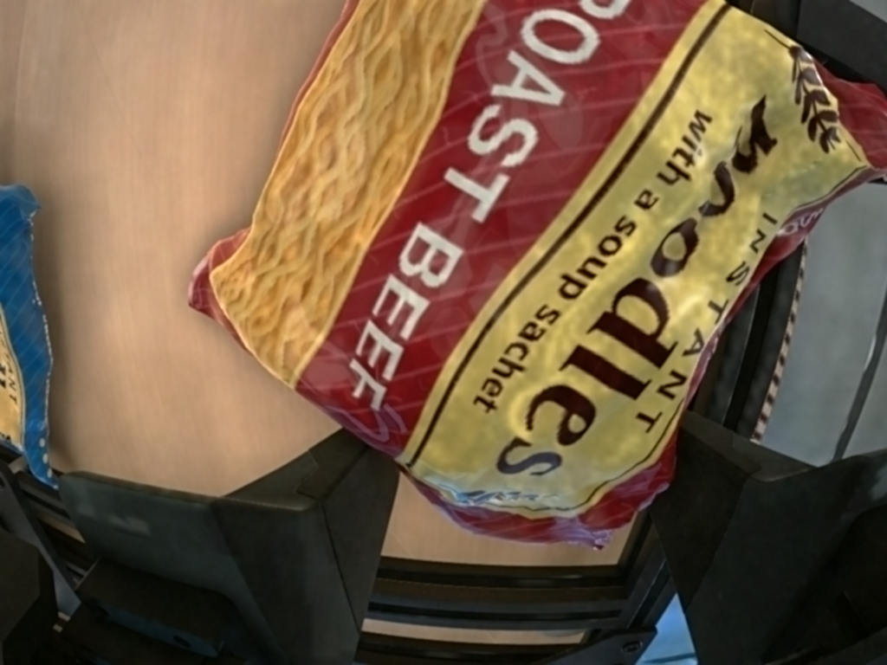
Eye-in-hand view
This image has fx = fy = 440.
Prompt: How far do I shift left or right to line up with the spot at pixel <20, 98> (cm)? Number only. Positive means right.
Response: -18.3

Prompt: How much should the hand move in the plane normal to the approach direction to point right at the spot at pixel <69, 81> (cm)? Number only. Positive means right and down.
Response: (-14.7, -10.8)

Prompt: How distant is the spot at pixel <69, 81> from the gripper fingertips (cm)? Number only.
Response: 18.3

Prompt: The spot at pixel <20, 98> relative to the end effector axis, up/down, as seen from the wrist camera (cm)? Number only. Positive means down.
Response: -11.2

